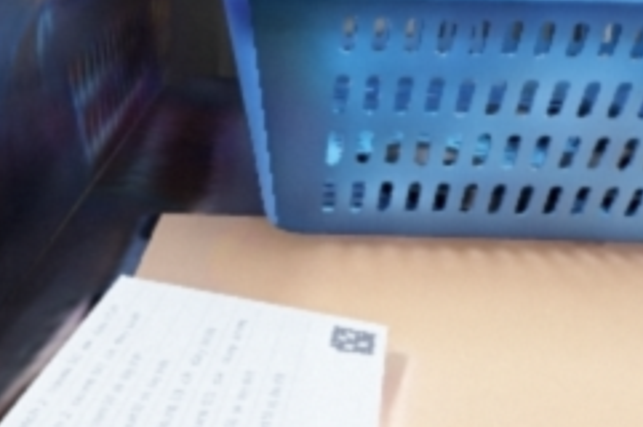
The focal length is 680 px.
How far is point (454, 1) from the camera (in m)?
0.229
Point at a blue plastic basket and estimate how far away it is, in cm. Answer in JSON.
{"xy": [305, 124], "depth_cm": 25.9}
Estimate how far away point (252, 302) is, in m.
0.240
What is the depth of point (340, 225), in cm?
28.7
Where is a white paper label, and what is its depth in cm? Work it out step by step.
Position in the image: (193, 356)
Edge pixels: (48, 363), (378, 410)
Size in the image = √((378 - 48)² + (410 - 363)²) = 333 px
True size ≈ 9.9 cm
Distance = focal length × true size / size in the image = 680 × 9.9 / 333 = 20.2 cm
